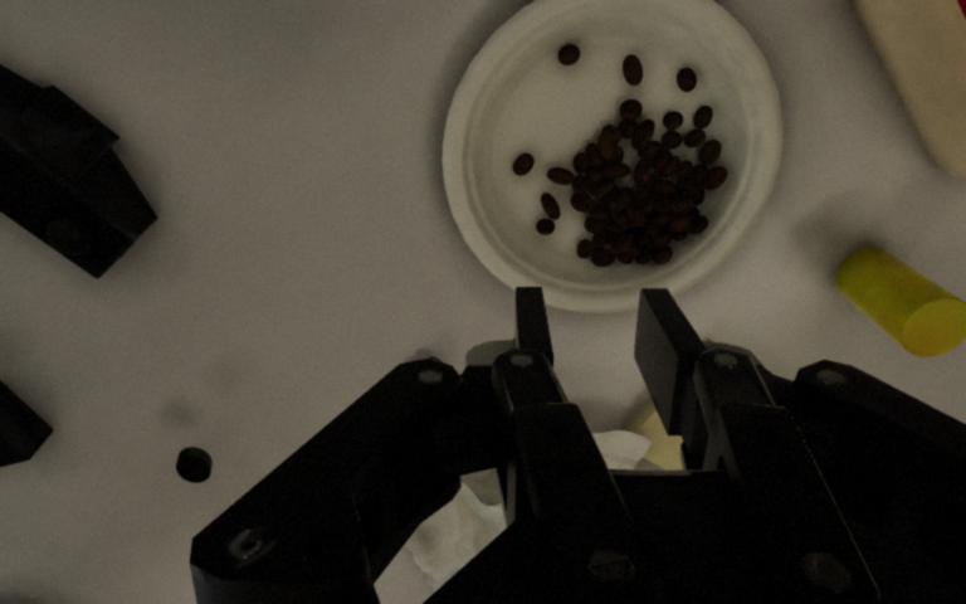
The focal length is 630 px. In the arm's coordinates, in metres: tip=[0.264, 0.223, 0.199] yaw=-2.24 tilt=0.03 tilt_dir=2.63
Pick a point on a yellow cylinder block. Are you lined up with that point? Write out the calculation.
Yellow cylinder block: pixel (866, 285)
Going straight down, the gripper lands at: (544, 176)
Gap right in the image ≈ 0.153 m
Gap up in the image ≈ -0.047 m
Image right, in the arm's axes = (cos(yaw), sin(yaw)) = (cos(-2.24), sin(-2.24)) = (-0.620, -0.784)
Image up, in the arm's axes = (-sin(yaw), cos(yaw)) = (0.784, -0.620)
Move = gap right × image right + gap up × image up = 0.153 × (-0.620, -0.784) + (-0.047) × (0.784, -0.620) = (-0.132, -0.091) m
Target = tip + move = (0.264, 0.223) + (-0.132, -0.091) = (0.132, 0.132) m
Length of the move = √((-0.132)² + (-0.091)²) = 0.160 m
Lined up (within 0.02 m)? 0.160 ≥ 0.02, so no
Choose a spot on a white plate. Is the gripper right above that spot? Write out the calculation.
White plate: pixel (493, 123)
Going straight down, the gripper lands at: (544, 176)
Gap right in the image ≈ -0.024 m
Gap up in the image ≈ 0.024 m
Image right, in the arm's axes = (cos(yaw), sin(yaw)) = (cos(-2.24), sin(-2.24)) = (-0.620, -0.784)
Image up, in the arm's axes = (-sin(yaw), cos(yaw)) = (0.784, -0.620)
Move = gap right × image right + gap up × image up = -0.024 × (-0.620, -0.784) + 0.024 × (0.784, -0.620) = (0.034, 0.004) m
Target = tip + move = (0.264, 0.223) + (0.034, 0.004) = (0.298, 0.227) m
Length of the move = √(0.034² + 0.004²) = 0.034 m
Lined up (within 0.02 m)? 0.034 ≥ 0.02, so no
